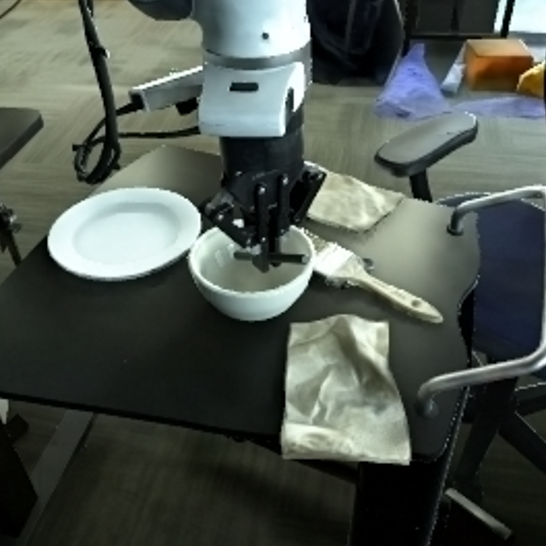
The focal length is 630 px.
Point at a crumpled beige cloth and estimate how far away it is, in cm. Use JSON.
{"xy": [346, 408], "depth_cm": 56.6}
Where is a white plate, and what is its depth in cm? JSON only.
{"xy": [112, 222], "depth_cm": 82.5}
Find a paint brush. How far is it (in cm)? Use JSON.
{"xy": [342, 271], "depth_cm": 70.8}
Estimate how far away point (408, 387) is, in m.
0.592
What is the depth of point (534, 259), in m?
1.055
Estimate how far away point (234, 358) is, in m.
0.631
